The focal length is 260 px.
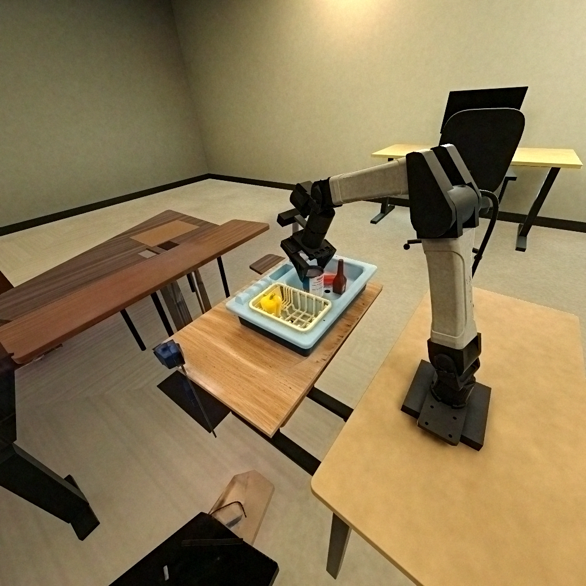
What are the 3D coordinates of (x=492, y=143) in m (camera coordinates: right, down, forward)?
(1.312, -0.980, 1.738)

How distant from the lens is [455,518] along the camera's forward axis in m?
0.407

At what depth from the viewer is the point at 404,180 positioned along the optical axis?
407mm

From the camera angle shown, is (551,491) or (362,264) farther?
(362,264)

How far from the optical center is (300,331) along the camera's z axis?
1.931 feet

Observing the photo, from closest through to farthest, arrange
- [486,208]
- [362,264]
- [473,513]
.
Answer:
[473,513] → [362,264] → [486,208]

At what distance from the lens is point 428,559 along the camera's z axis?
1.220 ft

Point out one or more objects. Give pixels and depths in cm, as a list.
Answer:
- blue clamp [170,359]: 57.7 cm
- yellow dish rack [254,305]: 69.0 cm

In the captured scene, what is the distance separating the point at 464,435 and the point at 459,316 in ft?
0.752

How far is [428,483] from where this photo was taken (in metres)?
0.445

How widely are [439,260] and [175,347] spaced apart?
550 mm

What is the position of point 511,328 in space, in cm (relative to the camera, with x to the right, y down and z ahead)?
(60.0, 9.7, 72.6)

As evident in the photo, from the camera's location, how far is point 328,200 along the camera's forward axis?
55.3 centimetres

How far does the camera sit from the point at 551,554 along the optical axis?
0.370m

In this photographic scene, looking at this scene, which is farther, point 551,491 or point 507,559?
point 551,491

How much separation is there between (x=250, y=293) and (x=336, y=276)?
255mm

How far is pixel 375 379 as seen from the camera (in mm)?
615

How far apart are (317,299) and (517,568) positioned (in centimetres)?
54.3
